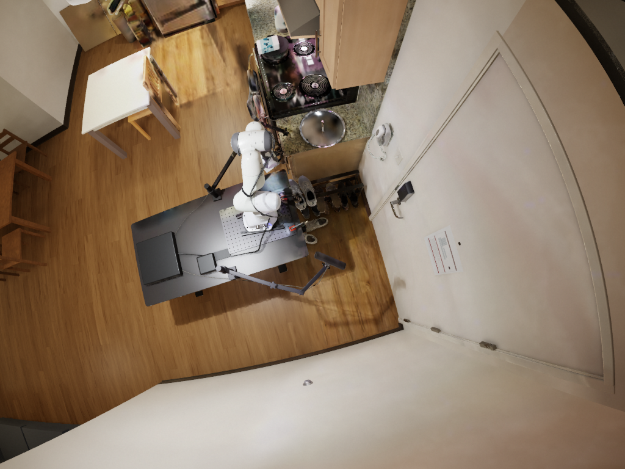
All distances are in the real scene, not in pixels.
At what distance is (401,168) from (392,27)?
0.809 m

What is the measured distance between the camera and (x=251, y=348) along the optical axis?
2630 mm

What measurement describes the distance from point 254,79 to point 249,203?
1180mm

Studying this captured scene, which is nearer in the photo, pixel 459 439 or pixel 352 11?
pixel 459 439

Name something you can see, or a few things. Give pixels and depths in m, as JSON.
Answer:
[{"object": "steel pan lid", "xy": [330, 132], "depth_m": 2.029}, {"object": "white door", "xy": [492, 220], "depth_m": 0.958}, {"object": "black shoe rack", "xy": [332, 177], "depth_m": 2.570}]

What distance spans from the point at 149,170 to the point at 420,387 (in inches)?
122.74

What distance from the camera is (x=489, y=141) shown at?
2.799ft

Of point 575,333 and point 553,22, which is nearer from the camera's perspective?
point 553,22

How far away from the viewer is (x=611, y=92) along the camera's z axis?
1.183ft

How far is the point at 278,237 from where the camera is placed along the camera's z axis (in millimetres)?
1977

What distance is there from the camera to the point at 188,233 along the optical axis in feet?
6.565

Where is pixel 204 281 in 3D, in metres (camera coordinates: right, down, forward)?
(-0.710, 0.306, 1.944)

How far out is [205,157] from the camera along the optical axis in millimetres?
2957

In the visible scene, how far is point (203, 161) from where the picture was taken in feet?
9.678

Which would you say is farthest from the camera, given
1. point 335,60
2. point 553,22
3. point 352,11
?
point 335,60

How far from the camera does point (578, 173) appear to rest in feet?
1.724

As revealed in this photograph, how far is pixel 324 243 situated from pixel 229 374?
1.446 metres

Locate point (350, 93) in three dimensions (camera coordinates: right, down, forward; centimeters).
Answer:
(26.1, -96.2, 197.3)
